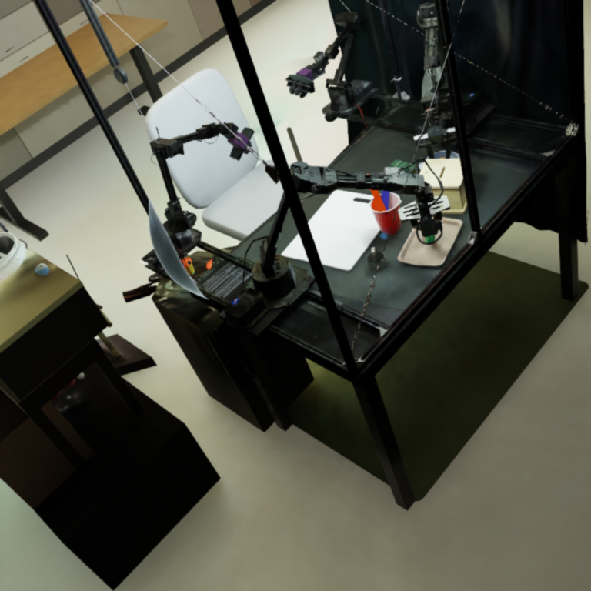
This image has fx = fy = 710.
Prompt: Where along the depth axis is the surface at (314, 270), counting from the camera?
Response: 5.5ft

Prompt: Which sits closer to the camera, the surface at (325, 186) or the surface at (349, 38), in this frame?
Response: the surface at (325, 186)

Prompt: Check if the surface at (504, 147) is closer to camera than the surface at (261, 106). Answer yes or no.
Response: no

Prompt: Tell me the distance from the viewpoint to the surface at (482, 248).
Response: 7.1ft

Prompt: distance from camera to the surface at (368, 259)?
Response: 7.3ft

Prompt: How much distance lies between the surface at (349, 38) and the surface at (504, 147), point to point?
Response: 2.7ft

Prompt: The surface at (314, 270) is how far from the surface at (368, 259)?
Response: 1.9ft

